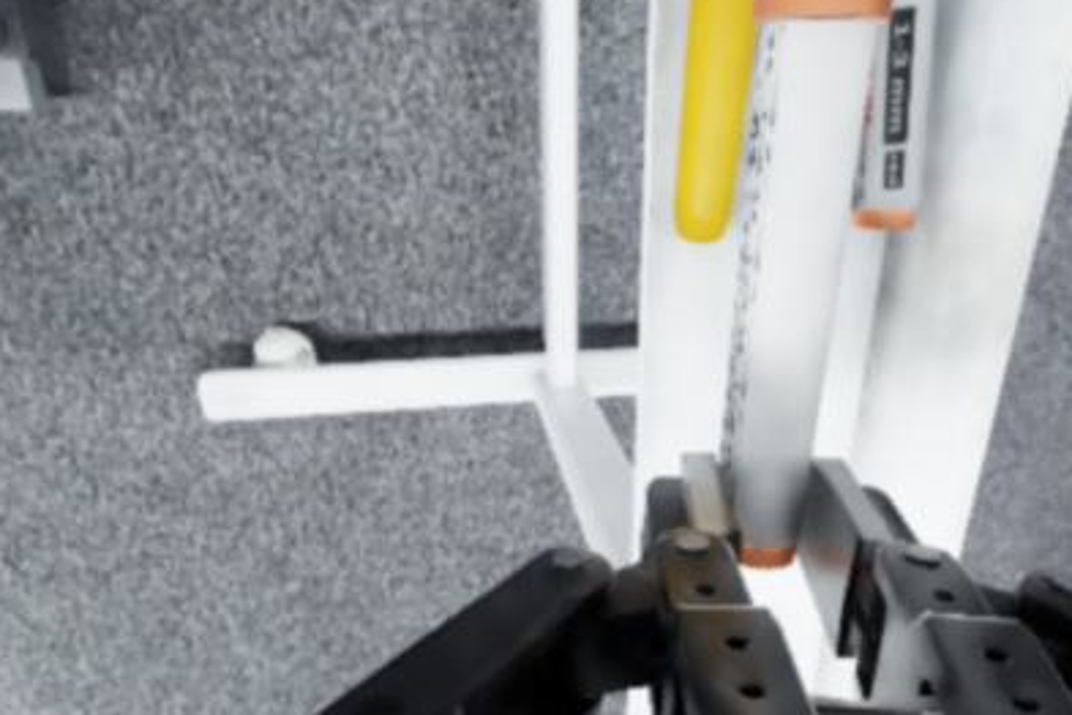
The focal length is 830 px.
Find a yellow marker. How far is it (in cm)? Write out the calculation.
Location: (716, 113)
Endpoints: (682, 86), (749, 92)
Size in the image = √((749 − 682)² + (92 − 86)²) = 67 px
True size ≈ 1.4 cm
Distance from the camera = focal length × true size / size in the image = 830 × 1.4 / 67 = 17.3 cm
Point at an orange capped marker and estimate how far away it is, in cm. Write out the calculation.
Location: (770, 391)
Endpoints: (736, 283), (836, 297)
Size in the image = √((836 − 736)² + (297 − 283)²) = 101 px
True size ≈ 1.7 cm
Distance from the camera = focal length × true size / size in the image = 830 × 1.7 / 101 = 14.0 cm
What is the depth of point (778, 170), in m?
0.13
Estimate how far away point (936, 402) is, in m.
0.21
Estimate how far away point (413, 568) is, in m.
1.12
